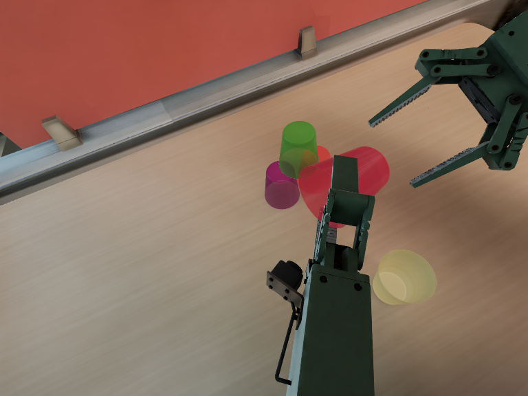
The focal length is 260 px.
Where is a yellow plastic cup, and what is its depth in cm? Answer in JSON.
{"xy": [392, 286], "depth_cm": 44.2}
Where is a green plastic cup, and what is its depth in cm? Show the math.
Location: (301, 143)
Opposite edges: (280, 149), (317, 149)
Apparent size = 317 - 280 = 37 px
Actual size: about 6.5 cm
Distance from the camera = focal length * actual size / apparent size = 260 * 6.5 / 37 = 45.7 cm
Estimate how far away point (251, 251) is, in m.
0.50
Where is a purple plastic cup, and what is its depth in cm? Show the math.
Location: (279, 191)
Opposite edges: (265, 184), (297, 184)
Apparent size = 297 - 265 = 32 px
Actual size: about 6.5 cm
Distance from the camera = focal length * actual size / apparent size = 260 * 6.5 / 32 = 52.8 cm
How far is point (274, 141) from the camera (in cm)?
65.3
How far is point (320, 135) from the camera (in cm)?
64.7
